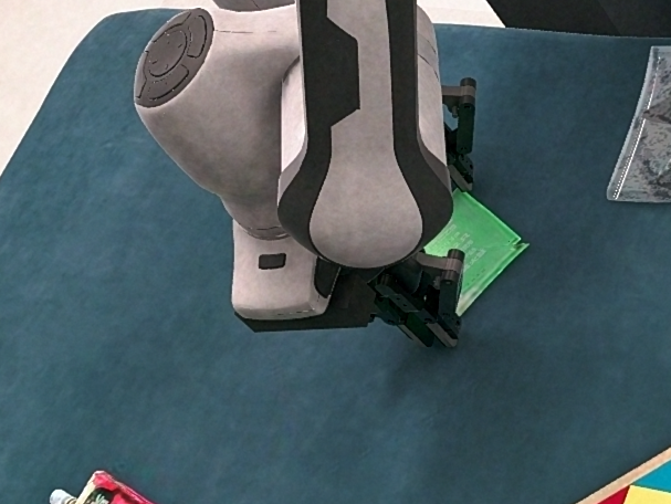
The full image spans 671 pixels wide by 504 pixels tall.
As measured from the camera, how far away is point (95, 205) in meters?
1.599

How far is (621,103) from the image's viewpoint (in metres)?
1.333

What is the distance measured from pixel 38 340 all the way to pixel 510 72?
474mm

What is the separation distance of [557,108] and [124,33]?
52.7 centimetres

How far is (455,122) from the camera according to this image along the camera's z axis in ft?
4.641

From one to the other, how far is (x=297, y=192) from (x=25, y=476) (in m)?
0.571

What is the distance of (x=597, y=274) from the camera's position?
1.258 m

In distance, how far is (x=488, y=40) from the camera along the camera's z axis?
1.446 m

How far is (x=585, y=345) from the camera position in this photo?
123.1cm

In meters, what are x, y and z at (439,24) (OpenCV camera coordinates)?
(0.088, -0.192, 1.487)

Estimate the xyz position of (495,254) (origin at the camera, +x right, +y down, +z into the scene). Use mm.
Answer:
(119, 2, 1311)

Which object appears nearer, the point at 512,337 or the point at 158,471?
the point at 512,337

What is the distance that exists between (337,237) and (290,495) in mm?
363

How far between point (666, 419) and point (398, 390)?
0.713ft

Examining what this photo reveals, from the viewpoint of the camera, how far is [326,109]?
0.936 m

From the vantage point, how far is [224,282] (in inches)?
57.32

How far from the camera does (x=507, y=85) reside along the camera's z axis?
1406 millimetres

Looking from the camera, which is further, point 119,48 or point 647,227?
point 119,48

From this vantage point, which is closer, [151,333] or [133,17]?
[151,333]

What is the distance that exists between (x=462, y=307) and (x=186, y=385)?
0.250 m

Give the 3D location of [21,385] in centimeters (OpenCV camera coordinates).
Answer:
(-27.0, 11.4, 152.0)

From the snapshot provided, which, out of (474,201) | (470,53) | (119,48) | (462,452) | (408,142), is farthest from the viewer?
(119,48)

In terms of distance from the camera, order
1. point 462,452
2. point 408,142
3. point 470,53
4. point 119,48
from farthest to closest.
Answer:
point 119,48 > point 470,53 > point 462,452 > point 408,142
